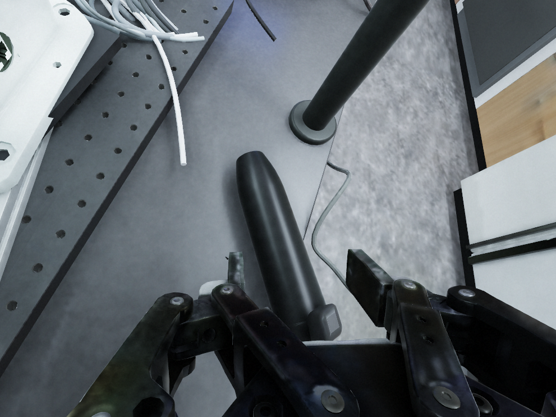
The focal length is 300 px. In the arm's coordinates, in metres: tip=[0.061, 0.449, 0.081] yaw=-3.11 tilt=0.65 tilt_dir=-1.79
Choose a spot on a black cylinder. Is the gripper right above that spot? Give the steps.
Black cylinder: at (276, 232)
Going straight down, the gripper lands at: (253, 285)
Gap right in the image ≈ 0.009 m
Gap up in the image ≈ 0.033 m
Image right, in the arm's axes = (cos(yaw), sin(yaw)) = (cos(-3.11), sin(-3.11)) = (-1.000, -0.032)
Image up, in the arm's axes = (-sin(yaw), cos(yaw)) = (0.032, -1.000)
Move = gap right × image right + gap up × image up = 0.009 × (-1.000, -0.032) + 0.033 × (0.032, -1.000) = (-0.008, -0.033) m
Goal = tip + move = (0.061, 0.449) + (-0.008, -0.033) = (0.053, 0.416) m
Distance to move = √((-0.008)² + (-0.033)²) = 0.034 m
Lined up (within 0.02 m)? 0.034 ≥ 0.02, so no
